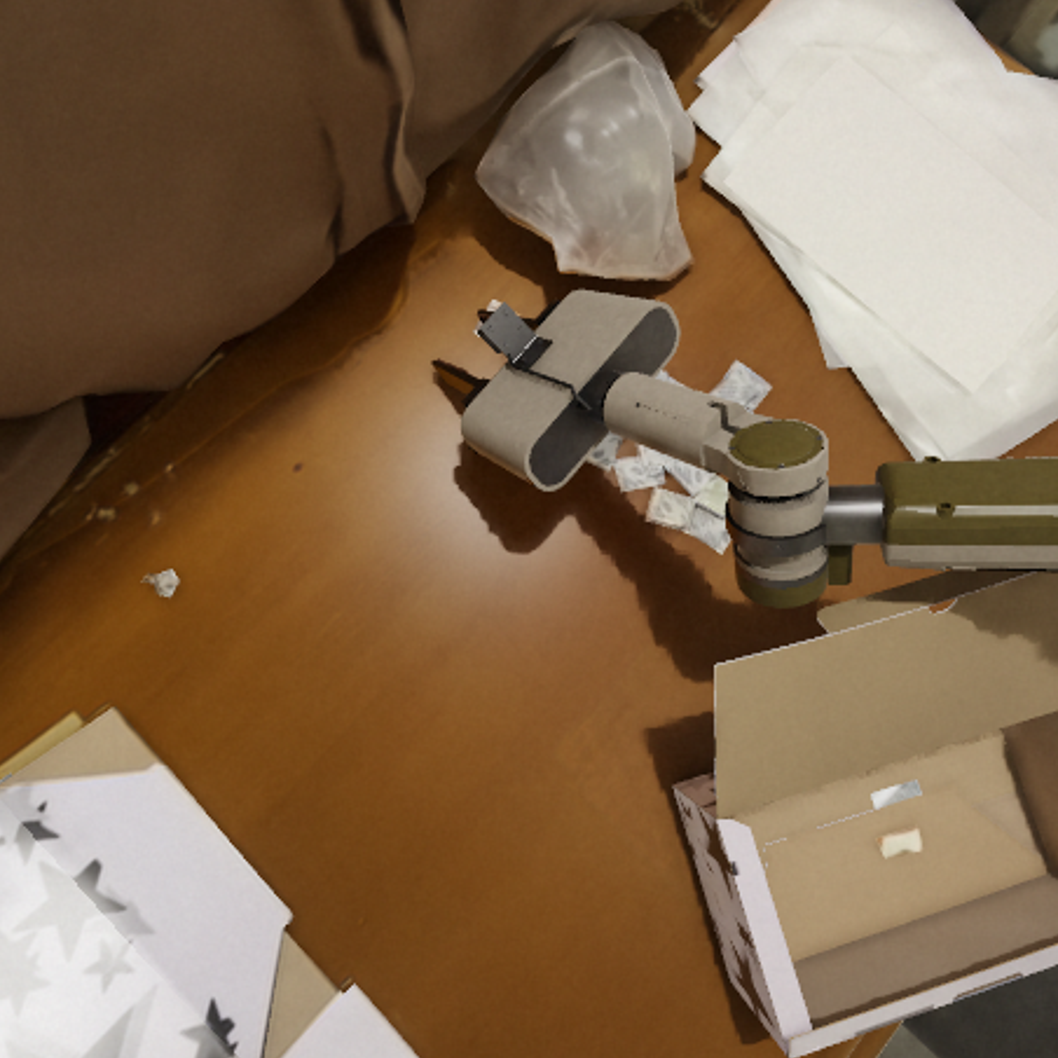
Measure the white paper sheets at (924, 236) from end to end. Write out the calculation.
Real size ≈ 28.8 cm
Edge pixels: (783, 117), (1029, 324)
Size in pixels = √((1029 − 783)² + (324 − 117)²) = 322 px
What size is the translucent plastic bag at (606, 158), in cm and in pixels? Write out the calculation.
Real size ≈ 18.1 cm
Edge pixels: (532, 84), (685, 237)
Size in pixels = √((685 − 532)² + (237 − 84)²) = 216 px
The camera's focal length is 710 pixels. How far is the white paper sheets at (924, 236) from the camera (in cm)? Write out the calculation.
Depth = focal length × real size / size in pixels = 710 × 28.8 / 322 = 63.5 cm
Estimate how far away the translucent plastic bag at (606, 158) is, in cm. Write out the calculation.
Depth = focal length × real size / size in pixels = 710 × 18.1 / 216 = 59.5 cm
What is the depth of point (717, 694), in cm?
40.9
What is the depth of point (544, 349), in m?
0.502
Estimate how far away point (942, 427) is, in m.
0.626
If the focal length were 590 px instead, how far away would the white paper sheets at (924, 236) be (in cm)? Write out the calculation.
Depth = focal length × real size / size in pixels = 590 × 28.8 / 322 = 52.8 cm
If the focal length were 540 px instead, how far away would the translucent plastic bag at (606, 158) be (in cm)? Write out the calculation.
Depth = focal length × real size / size in pixels = 540 × 18.1 / 216 = 45.2 cm
